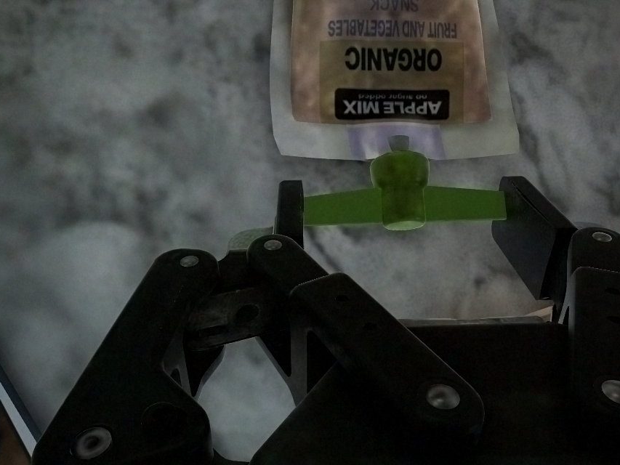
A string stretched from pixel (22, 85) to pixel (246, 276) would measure fourteen centimetres.
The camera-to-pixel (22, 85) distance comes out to twenty centimetres.
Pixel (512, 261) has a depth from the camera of fifteen centimetres.
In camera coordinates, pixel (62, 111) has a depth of twenty centimetres.
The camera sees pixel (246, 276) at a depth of twelve centimetres.
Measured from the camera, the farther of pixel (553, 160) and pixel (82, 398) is pixel (553, 160).
